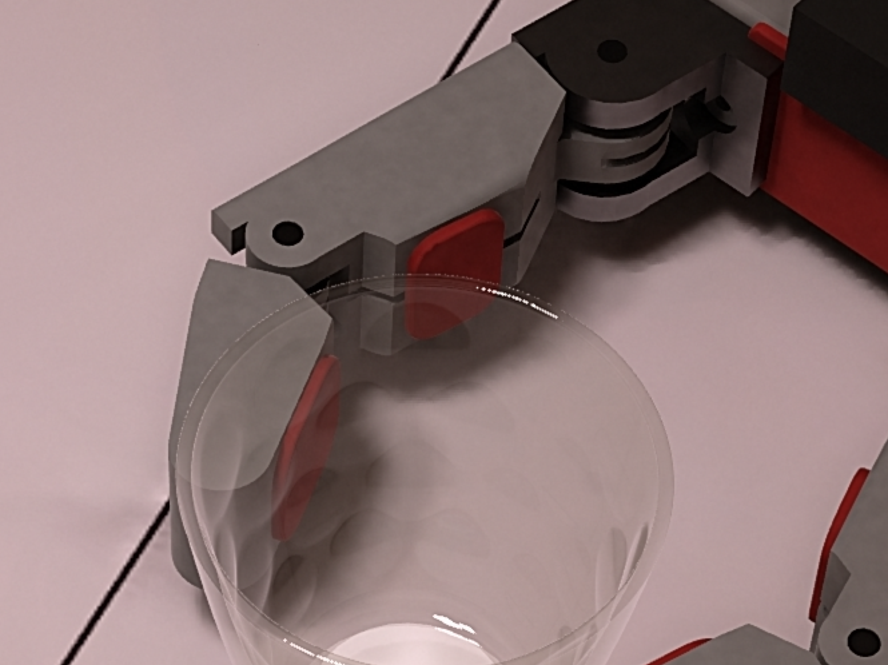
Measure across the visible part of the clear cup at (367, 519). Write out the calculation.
Physical size ≈ 8.3 cm
Edge pixels: (187, 411), (606, 662)
Apparent size = √((606 - 187)² + (662 - 411)²) = 488 px
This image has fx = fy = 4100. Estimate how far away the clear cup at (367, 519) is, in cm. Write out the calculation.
Depth = focal length · physical size / apparent size = 4100 · 8.3 / 488 = 69.7 cm
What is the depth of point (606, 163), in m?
0.803
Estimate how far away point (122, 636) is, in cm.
78.5
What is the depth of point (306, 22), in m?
0.875
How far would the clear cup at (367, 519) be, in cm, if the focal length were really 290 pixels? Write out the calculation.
Depth = focal length · physical size / apparent size = 290 · 8.3 / 488 = 4.9 cm
